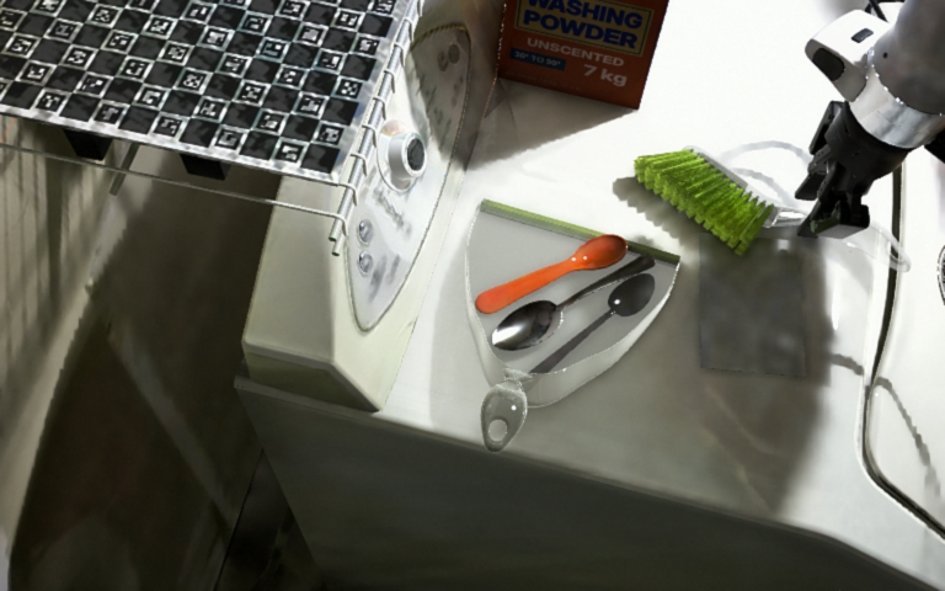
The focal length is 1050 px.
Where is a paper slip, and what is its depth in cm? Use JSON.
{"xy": [746, 323], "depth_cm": 100.9}
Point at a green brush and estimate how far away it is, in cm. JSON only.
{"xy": [681, 179], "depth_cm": 105.5}
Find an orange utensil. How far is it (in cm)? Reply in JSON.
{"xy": [614, 245], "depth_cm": 104.1}
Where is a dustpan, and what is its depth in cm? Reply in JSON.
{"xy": [507, 257], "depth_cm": 103.7}
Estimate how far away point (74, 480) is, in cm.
113.3
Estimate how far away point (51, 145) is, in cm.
93.6
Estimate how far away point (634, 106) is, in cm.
112.6
